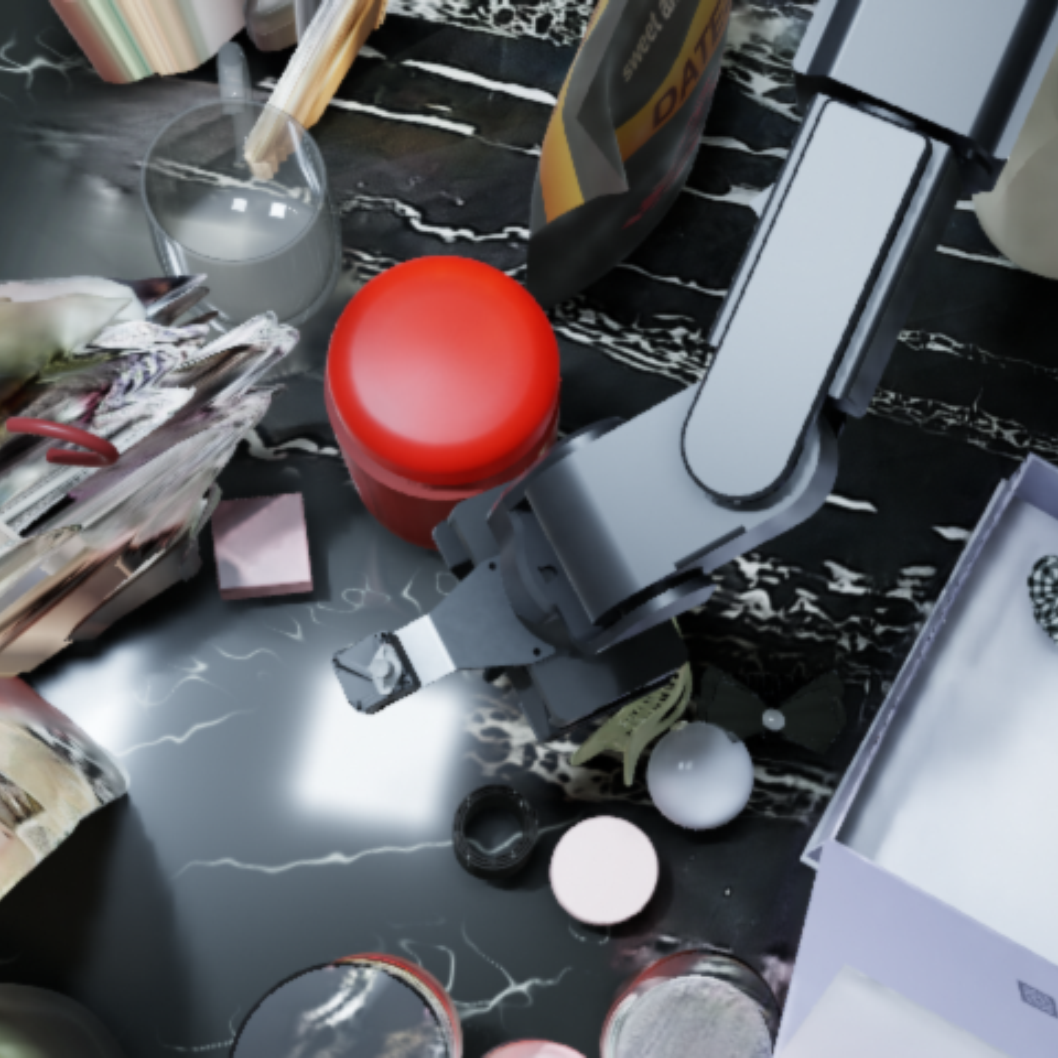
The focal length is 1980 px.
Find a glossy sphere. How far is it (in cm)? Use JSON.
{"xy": [697, 794], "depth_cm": 94.8}
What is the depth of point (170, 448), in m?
0.859
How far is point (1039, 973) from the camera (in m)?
0.922
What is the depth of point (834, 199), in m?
0.714
